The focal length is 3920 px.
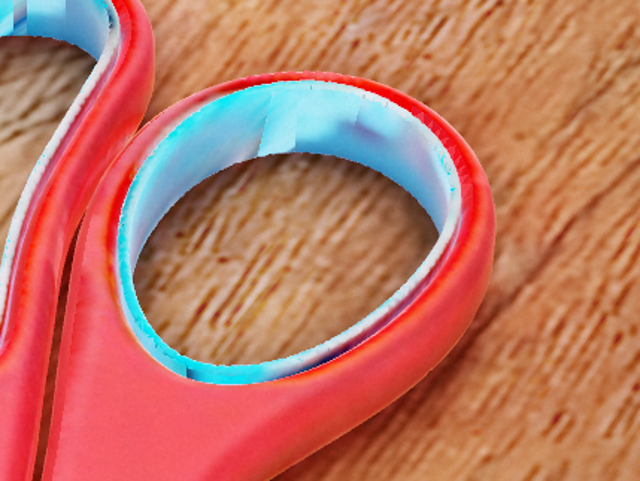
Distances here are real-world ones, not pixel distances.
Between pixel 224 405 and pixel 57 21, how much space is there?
0.067 metres

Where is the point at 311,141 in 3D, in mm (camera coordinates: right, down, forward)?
(-1, -11, 424)

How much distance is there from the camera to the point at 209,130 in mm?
418

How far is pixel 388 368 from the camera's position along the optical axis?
1.290ft

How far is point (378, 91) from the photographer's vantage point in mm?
419

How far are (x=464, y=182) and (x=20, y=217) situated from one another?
0.153 feet

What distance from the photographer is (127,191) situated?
40.8 centimetres

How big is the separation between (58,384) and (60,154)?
0.034m

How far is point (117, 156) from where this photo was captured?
1.351ft

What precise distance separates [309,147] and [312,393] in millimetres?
45

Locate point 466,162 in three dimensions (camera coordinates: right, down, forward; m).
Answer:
(0.015, -0.008, 0.412)

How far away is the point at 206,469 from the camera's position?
1.246 ft

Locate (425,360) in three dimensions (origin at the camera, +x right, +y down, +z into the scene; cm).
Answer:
(1.1, 1.2, 39.8)

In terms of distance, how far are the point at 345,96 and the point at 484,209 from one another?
2.2 centimetres

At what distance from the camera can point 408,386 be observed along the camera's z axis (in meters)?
0.398

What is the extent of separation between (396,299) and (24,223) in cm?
4.0

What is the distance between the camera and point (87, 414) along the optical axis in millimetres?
384

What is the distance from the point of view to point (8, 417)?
383 millimetres

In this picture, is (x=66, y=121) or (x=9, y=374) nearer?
(x=9, y=374)

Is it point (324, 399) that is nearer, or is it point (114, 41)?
point (324, 399)
